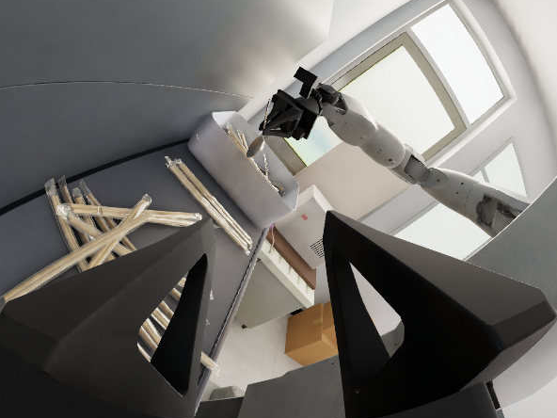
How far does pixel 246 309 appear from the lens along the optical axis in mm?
1449

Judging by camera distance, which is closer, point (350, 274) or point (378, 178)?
point (350, 274)

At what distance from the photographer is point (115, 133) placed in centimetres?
27.7

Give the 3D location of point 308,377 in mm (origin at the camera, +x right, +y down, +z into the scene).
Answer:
(64, 349, 432)

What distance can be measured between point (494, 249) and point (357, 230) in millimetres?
404

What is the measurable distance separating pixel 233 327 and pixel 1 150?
1.594 meters

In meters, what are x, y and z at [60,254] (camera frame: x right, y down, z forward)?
(-0.238, 0.052, 0.197)

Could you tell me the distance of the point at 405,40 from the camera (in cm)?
126.6

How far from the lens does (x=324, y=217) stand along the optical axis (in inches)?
54.57

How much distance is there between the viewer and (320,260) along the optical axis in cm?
149.5

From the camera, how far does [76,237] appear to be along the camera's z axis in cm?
22.5

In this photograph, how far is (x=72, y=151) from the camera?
219 mm

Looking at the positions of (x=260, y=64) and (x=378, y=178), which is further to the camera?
(x=378, y=178)

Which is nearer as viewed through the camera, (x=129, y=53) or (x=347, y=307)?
(x=347, y=307)

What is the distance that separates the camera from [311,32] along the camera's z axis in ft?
1.580

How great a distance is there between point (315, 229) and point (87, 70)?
1.350m

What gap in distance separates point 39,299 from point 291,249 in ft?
4.859
